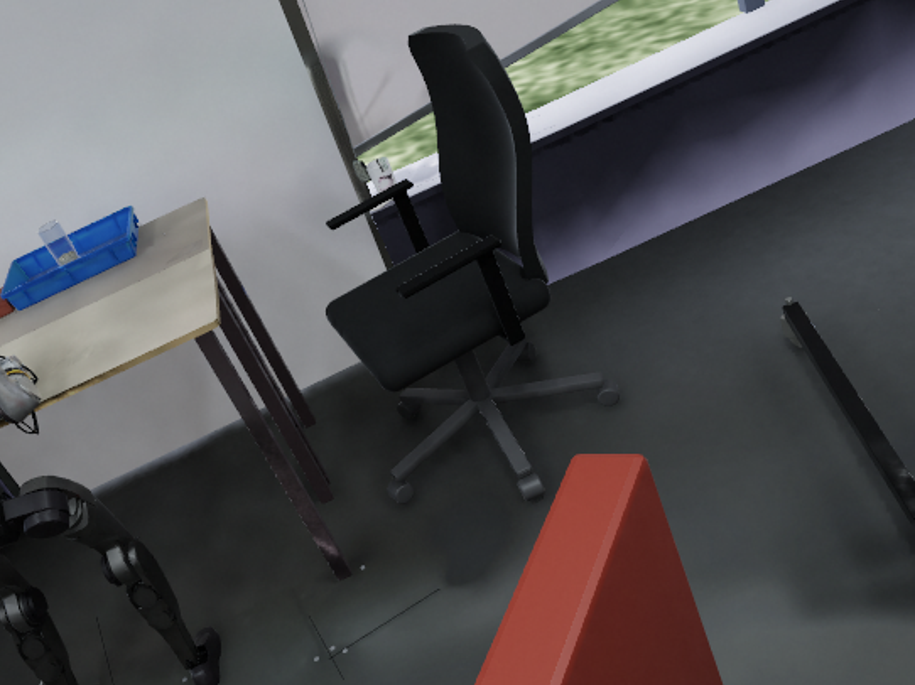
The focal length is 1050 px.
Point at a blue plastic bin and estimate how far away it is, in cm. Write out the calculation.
Position in the image: (24, 274)
Endpoints: (1, 292), (138, 228)
Size in pixels = sqrt((138 - 1)^2 + (292 - 228)^2) = 151 px
True size ≈ 37.9 cm
Depth = focal length * true size / size in pixels = 1050 * 37.9 / 151 = 263.5 cm
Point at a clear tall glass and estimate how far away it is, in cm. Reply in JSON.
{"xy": [53, 231], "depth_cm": 267.1}
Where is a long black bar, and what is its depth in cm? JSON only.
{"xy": [819, 351], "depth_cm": 234.0}
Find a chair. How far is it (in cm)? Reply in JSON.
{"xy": [481, 179], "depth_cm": 254.5}
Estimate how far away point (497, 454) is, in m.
2.713
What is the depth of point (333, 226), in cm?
266.7
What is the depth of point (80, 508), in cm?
216.8
